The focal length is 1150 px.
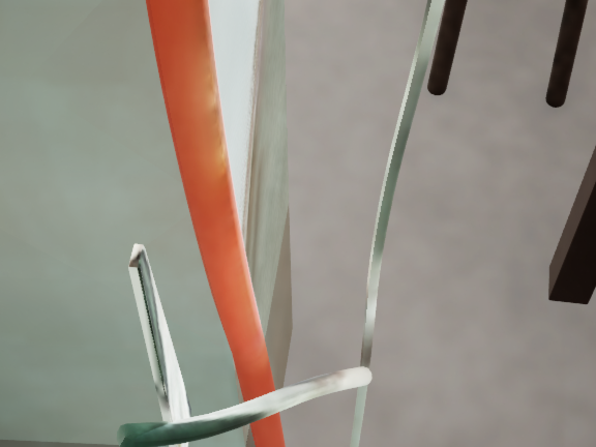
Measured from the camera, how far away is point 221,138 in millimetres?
536

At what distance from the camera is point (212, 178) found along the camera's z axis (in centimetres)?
55.5

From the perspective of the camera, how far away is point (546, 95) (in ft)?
4.734

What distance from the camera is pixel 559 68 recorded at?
4.548ft

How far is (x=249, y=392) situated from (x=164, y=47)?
0.414 meters

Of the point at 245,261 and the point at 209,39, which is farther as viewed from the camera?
the point at 245,261

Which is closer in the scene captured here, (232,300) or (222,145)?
(222,145)

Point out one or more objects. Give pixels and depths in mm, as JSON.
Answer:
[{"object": "dark brown rod", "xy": [572, 27], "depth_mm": 1323}]

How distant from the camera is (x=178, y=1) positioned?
1.456ft

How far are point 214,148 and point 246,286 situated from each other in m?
0.162

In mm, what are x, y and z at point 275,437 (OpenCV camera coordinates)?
(-18, 173, 936)

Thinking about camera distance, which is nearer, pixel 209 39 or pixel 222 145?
pixel 209 39

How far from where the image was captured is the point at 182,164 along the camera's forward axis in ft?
1.798

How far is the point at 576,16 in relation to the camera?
1307 millimetres

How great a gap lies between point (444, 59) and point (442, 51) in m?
0.014

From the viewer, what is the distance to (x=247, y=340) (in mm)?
745

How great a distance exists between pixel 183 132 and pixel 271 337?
0.553 m

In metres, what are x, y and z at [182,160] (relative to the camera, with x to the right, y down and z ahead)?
(-0.054, -0.029, 0.545)
